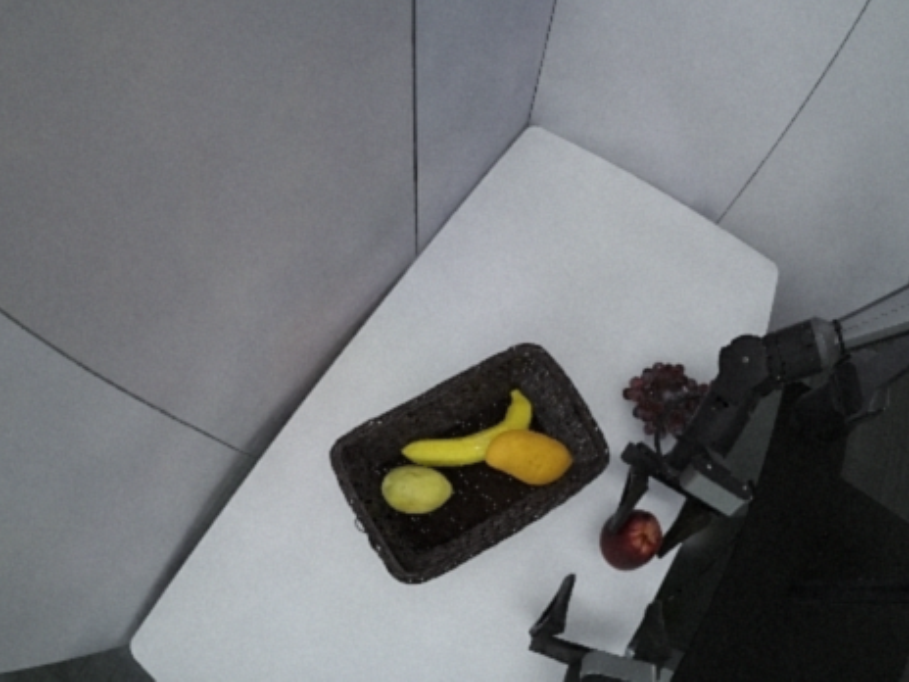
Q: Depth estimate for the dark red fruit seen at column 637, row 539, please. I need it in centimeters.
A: Approximately 41.9 cm
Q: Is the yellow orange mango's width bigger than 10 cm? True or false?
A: False
